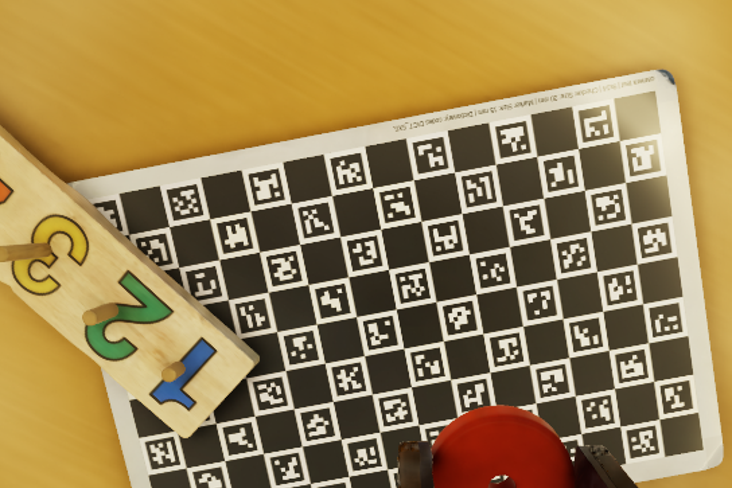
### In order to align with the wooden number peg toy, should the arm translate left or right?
left

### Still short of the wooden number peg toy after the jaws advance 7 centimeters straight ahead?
yep

